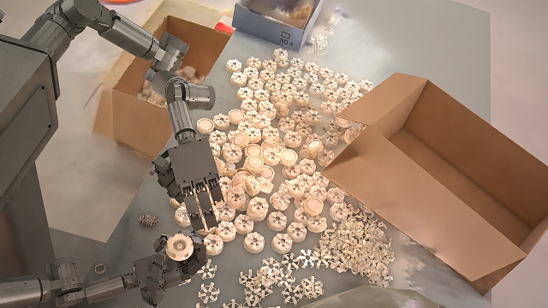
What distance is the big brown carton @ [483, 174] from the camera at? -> 1.97 m.
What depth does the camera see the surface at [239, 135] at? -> 1.86 m.
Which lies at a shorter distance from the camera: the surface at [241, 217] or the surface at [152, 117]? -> The surface at [241, 217].
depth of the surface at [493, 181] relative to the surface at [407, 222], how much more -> 0.43 m.
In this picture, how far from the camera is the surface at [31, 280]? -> 1.20 m.
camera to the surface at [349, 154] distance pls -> 1.65 m.
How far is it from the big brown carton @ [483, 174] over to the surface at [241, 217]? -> 0.95 m.
